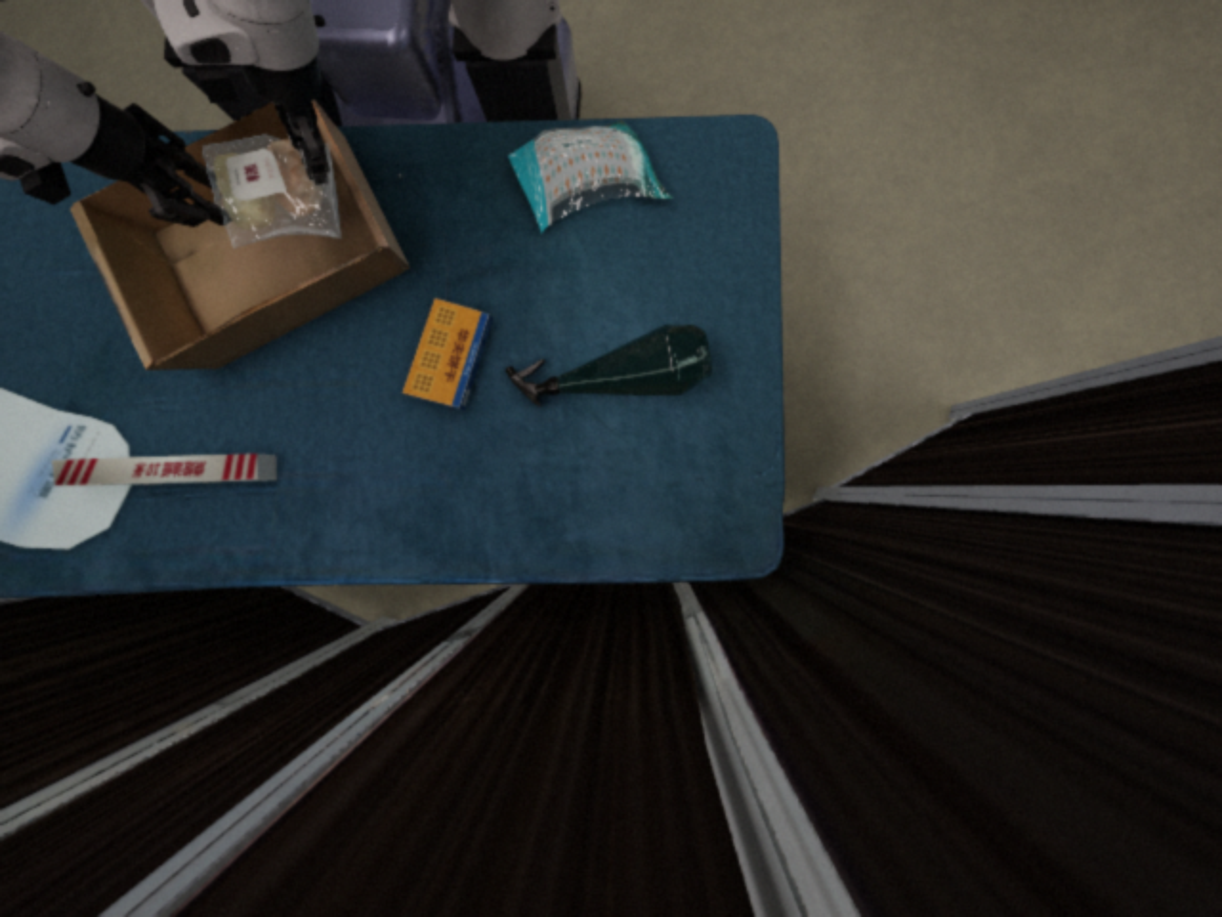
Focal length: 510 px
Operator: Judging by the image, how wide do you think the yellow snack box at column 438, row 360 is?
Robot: 3.9 inches
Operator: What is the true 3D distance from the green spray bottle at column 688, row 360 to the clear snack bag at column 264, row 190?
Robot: 23.3 inches
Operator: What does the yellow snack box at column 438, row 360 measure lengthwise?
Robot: 6.3 inches
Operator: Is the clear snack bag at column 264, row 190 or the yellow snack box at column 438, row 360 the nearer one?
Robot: the clear snack bag
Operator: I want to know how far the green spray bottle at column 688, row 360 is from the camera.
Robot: 28.2 inches
